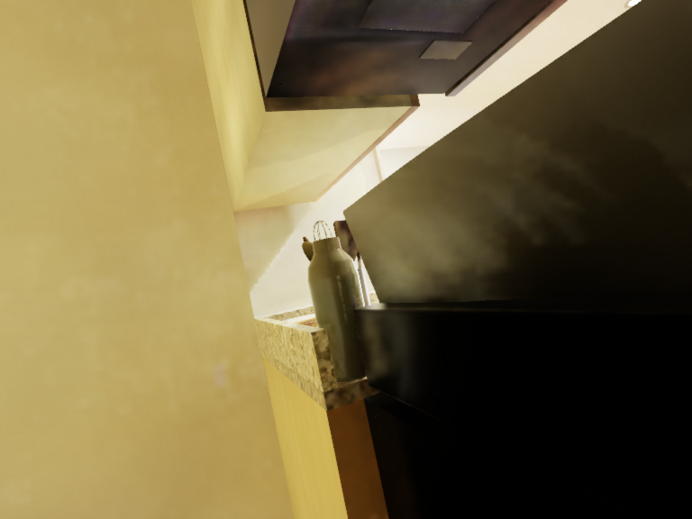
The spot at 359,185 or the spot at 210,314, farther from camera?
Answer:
spot at 359,185
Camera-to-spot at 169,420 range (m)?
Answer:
1.25
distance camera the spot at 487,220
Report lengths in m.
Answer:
0.36
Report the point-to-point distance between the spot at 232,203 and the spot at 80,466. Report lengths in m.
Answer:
0.91
